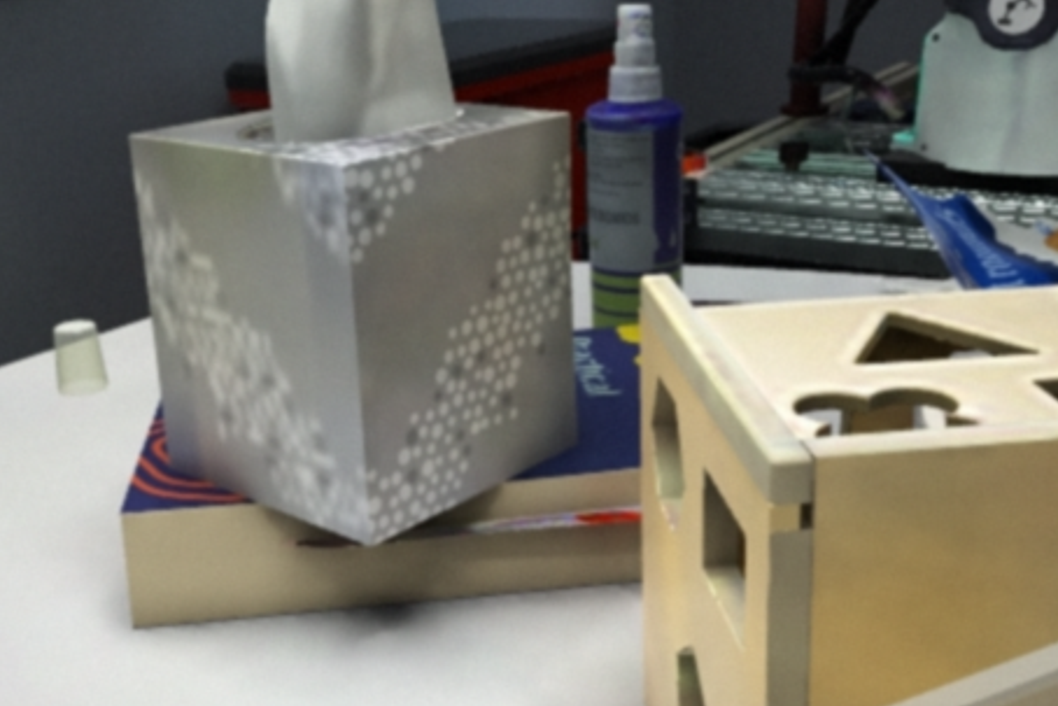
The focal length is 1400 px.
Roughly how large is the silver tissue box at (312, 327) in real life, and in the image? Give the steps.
Real size ≈ 15.4 cm
Edges: (153, 333), (573, 318)
Apparent size = √((573 − 153)² + (333 − 318)²) = 420 px
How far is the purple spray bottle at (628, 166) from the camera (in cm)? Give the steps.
Real size ≈ 5.0 cm
Edges: (587, 166), (682, 166)
Apparent size = 682 − 587 = 95 px
Depth = focal length × real size ÷ apparent size = 1400 × 5.0 ÷ 95 = 73.7 cm
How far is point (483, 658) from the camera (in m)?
0.48
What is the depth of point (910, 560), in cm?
28.2
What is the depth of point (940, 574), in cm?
28.4
